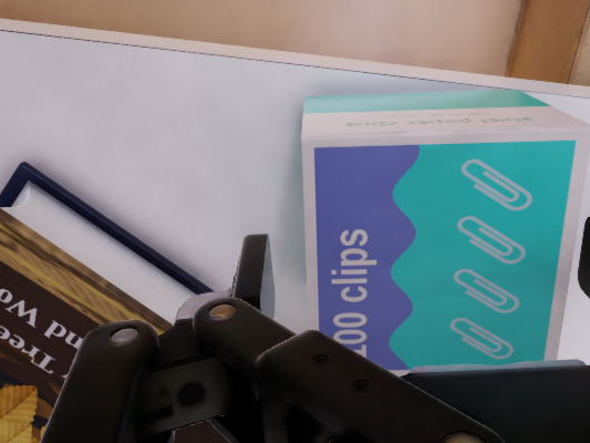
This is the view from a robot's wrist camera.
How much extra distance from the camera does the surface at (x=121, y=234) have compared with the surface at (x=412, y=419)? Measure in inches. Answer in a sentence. The surface at (x=121, y=234) is farther from the camera than the surface at (x=412, y=419) by 5.2 in.
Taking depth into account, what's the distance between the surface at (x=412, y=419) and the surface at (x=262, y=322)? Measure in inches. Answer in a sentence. The direct distance between the surface at (x=412, y=419) and the surface at (x=262, y=322) works out to 1.6 in.
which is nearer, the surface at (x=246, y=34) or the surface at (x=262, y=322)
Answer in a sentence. In the comparison between the surface at (x=246, y=34) and the surface at (x=262, y=322), the closer to the camera is the surface at (x=262, y=322).
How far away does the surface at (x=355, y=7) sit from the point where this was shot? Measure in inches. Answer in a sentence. Seen from the camera, the surface at (x=355, y=7) lies at a depth of 13.0 in.
